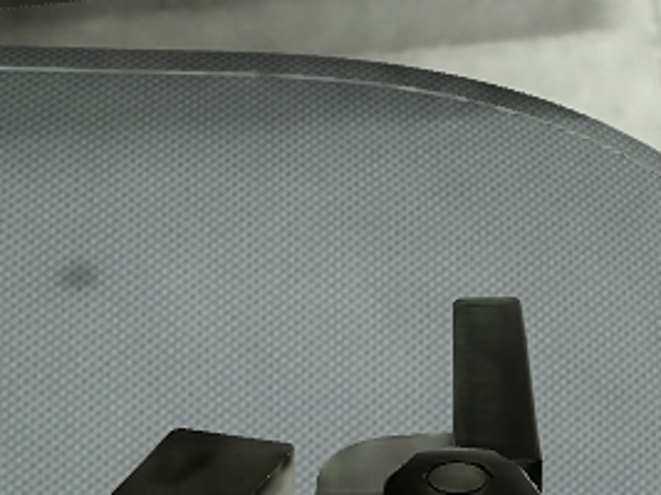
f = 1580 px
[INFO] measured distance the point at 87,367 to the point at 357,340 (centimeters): 7.5
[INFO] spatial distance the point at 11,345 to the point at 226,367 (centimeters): 5.9
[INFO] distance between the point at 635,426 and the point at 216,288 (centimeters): 12.5
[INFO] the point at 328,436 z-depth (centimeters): 44.3
